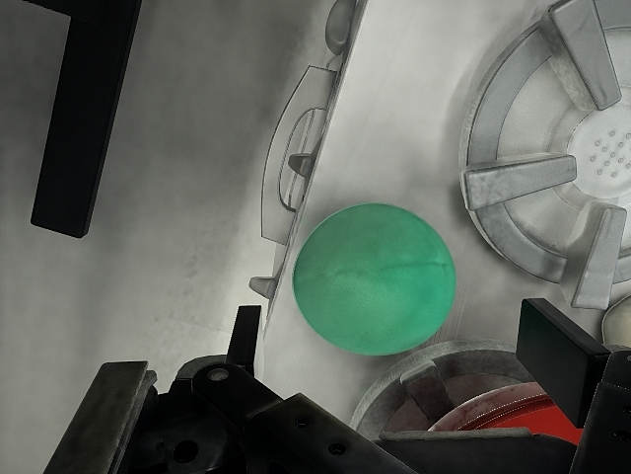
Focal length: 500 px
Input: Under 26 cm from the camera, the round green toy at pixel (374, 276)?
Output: Yes.
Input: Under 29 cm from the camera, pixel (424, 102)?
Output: Yes.
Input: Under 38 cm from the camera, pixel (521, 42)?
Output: Yes.
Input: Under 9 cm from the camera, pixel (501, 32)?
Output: No.
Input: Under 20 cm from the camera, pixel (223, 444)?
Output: Yes.
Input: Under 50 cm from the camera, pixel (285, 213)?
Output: Yes.
